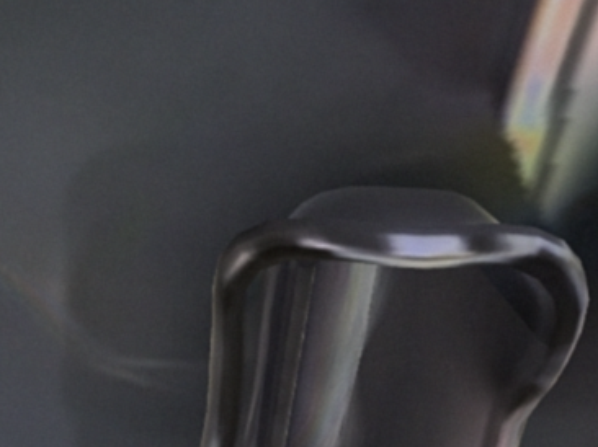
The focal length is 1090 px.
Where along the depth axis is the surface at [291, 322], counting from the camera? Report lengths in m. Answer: Estimated at 0.173 m.
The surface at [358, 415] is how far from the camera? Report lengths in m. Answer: The surface at [358, 415] sits about 0.215 m away.
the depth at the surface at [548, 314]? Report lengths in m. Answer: Roughly 0.159 m.
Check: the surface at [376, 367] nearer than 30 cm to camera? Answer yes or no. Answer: Yes
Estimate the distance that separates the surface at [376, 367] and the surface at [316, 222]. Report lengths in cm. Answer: It comes to 6.8 cm.
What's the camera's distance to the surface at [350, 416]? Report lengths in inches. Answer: Somewhere near 8.5 in.
